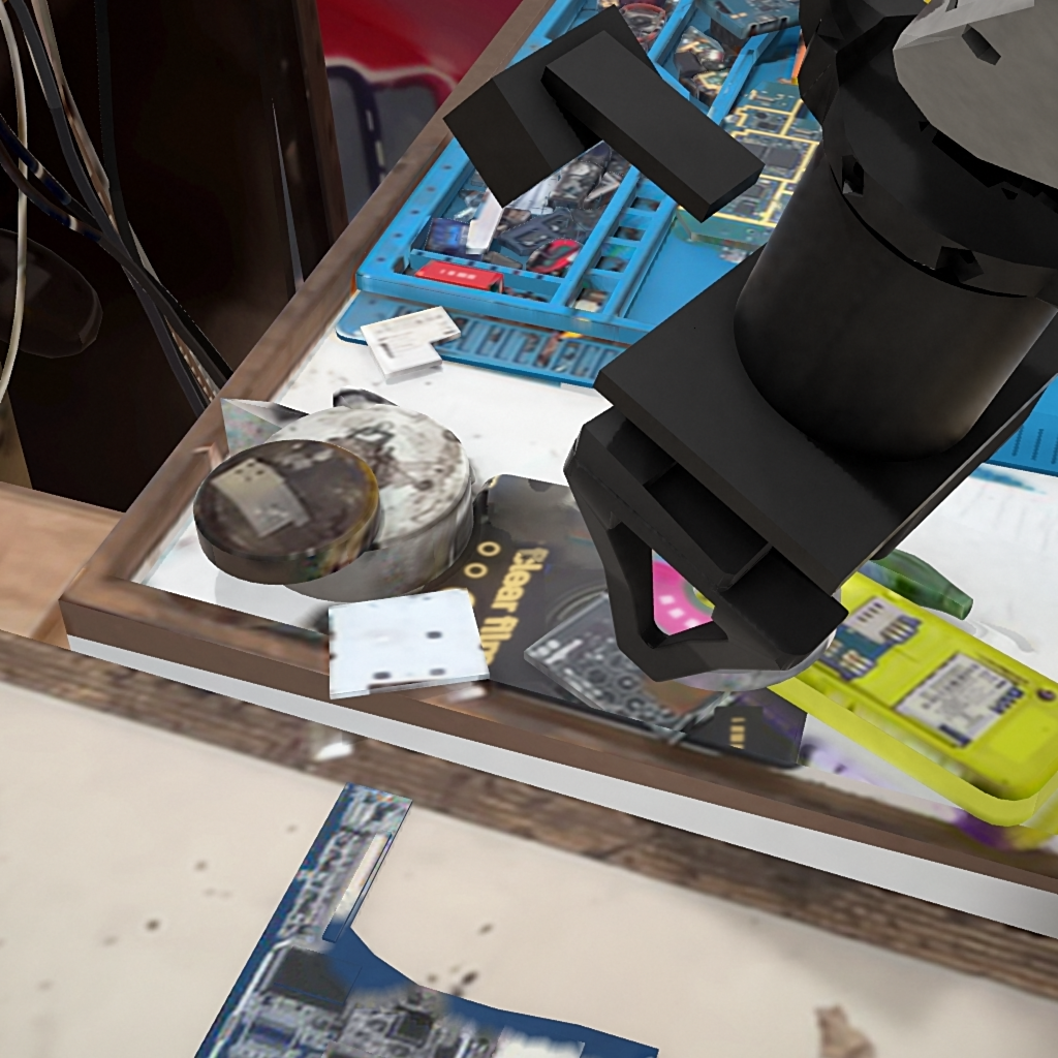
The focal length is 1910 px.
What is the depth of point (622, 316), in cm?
65.0
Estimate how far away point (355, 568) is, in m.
0.55
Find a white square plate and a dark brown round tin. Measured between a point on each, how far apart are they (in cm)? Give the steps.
White square plate: at (360, 643), depth ≈ 52.4 cm
Dark brown round tin: at (331, 525), depth ≈ 53.3 cm
Offset in the image plane ≈ 3.3 cm
Depth offset = 53.3 - 52.4 = 0.9 cm
Distance = √(offset in the image plane² + depth offset²) = √(3.3² + 0.9²) = 3.4 cm
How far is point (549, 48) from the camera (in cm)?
42.0
